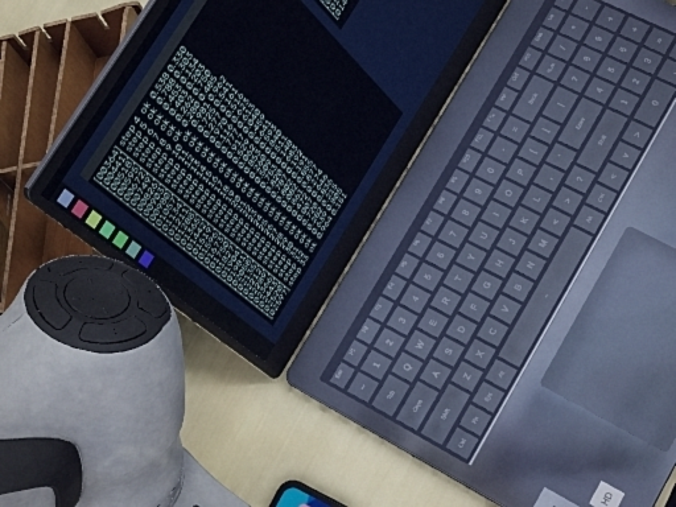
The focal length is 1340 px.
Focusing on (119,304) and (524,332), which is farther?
(524,332)

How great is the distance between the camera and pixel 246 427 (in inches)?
34.83

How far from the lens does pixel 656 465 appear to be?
82.5cm

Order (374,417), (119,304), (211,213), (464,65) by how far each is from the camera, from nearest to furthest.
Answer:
(119,304) → (211,213) → (374,417) → (464,65)

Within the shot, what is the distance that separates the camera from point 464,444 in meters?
0.848

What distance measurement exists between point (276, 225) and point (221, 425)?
0.472 ft

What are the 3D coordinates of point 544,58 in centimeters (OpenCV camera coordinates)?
(14.2, -13.4, 92.0)

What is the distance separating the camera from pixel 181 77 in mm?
769

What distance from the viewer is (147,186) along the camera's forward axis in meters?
0.772

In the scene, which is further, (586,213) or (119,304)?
(586,213)

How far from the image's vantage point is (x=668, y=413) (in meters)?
0.834

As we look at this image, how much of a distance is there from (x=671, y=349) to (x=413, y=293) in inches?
6.64

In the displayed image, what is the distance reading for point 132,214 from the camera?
2.525 ft

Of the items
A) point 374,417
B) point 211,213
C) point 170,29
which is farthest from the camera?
point 374,417

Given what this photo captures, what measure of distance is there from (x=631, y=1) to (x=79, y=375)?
49.8 cm

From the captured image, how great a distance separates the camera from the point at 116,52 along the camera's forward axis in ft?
2.423

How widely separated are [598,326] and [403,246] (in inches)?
5.48

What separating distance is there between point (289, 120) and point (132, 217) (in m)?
0.125

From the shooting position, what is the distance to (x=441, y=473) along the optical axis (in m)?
0.851

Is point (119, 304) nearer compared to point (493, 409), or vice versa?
point (119, 304)

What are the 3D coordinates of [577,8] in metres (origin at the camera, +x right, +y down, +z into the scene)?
(0.167, -0.170, 0.928)

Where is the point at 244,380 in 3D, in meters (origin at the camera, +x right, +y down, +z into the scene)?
(-0.062, 0.085, 0.895)

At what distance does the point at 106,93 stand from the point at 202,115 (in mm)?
69
